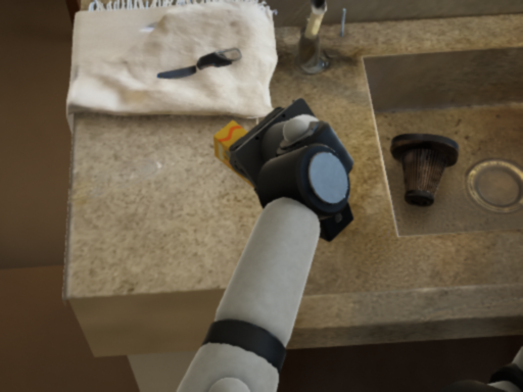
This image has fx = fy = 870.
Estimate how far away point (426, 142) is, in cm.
131.4
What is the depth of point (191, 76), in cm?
111.9
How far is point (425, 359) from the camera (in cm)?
129.6
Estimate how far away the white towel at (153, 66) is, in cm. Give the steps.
Physical size ≈ 26.5 cm
Opposite edges: (71, 66), (275, 66)
Apparent size = 275 - 71 = 204 px
Depth = focal length · physical size / apparent size = 870 · 26.5 / 204 = 113.0 cm
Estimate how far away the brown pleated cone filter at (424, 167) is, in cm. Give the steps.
Physical size ≈ 11.4 cm
Opposite edges: (424, 133), (424, 207)
Apparent size = 207 - 133 = 74 px
Depth = focal length · physical size / apparent size = 870 · 11.4 / 74 = 134.0 cm
